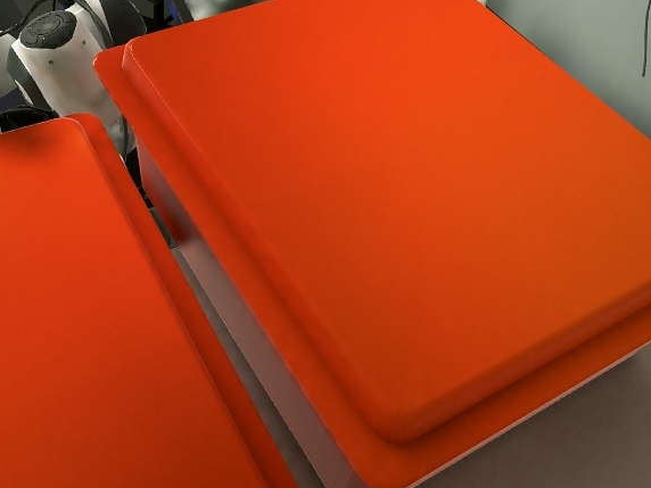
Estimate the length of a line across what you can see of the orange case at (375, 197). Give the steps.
Actual size ≈ 36.4 cm
Edges: (209, 298), (574, 78)
Apparent size = sqrt((574 - 209)^2 + (298 - 78)^2) = 426 px
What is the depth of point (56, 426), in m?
0.463
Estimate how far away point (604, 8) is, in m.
2.244
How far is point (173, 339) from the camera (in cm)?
50.9
